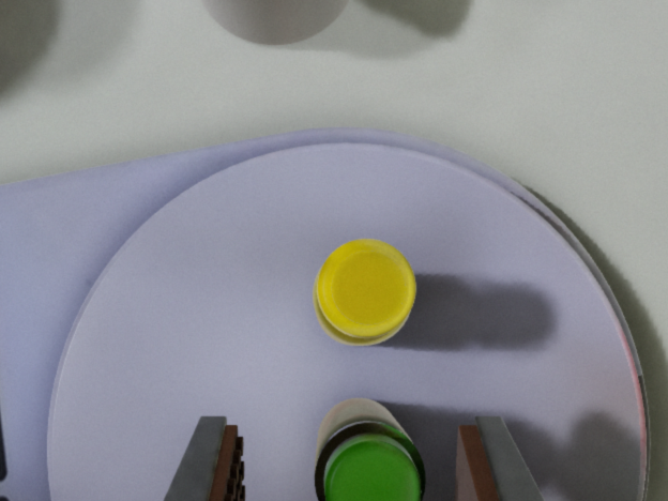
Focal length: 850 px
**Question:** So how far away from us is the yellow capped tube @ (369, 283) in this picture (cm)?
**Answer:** Roughly 13.8 cm from the viewpoint.

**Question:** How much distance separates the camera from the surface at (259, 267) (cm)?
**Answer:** About 20.6 cm.

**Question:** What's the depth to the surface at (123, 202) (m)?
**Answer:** Close to 0.222 m.

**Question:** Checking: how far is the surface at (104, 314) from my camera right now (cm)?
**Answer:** Somewhere near 20.5 cm.

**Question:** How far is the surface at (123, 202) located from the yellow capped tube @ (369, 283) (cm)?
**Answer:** Around 10.6 cm.

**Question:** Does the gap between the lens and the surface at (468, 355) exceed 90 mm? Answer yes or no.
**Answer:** Yes.

